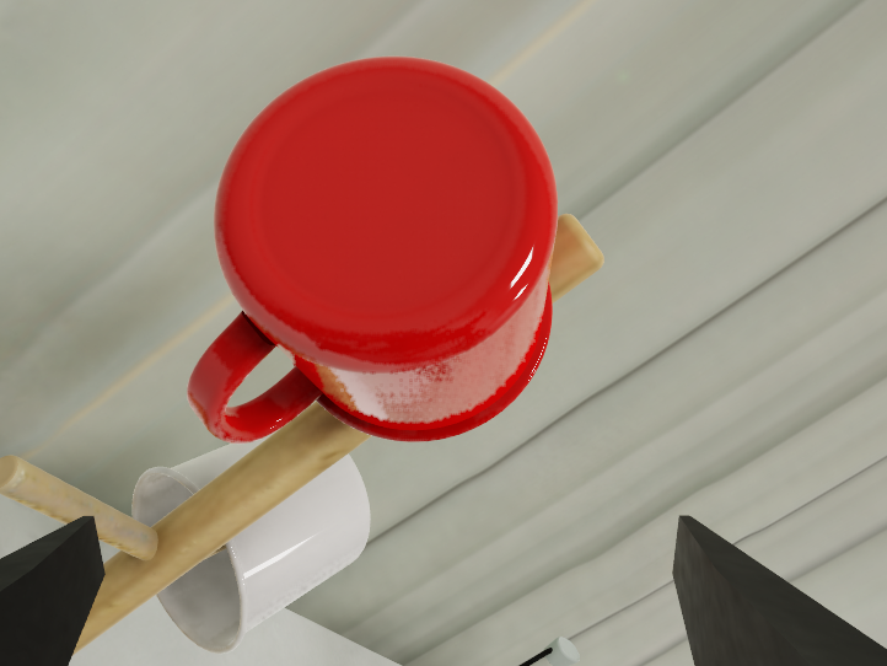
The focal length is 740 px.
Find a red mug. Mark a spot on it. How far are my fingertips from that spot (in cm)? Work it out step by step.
Where the fingertips would meet: pixel (388, 555), depth ≈ 10.7 cm
Red mug: pixel (434, 204), depth ≈ 13.9 cm
Ahead = object depth − fingertip depth = 13.9 − 10.7 = 3.2 cm
Right of the fingertips ≈ 0.6 cm
Down from the fingertips ≈ -5.5 cm
Distance = √(ahead² + right² + down²) = √(3.2² + 0.6² + (-5.5)²) = 6.4 cm
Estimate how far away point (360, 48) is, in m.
0.32
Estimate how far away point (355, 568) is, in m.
0.52
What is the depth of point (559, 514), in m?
0.53
